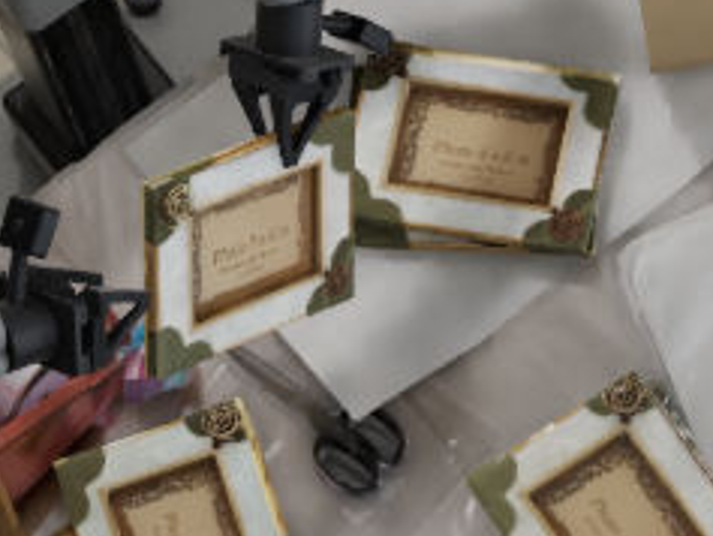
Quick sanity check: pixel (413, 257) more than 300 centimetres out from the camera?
yes
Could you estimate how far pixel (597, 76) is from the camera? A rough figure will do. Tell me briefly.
Maybe 405 centimetres.
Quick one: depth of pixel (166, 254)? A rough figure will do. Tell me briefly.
368 centimetres from the camera.
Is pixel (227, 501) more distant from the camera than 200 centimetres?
yes
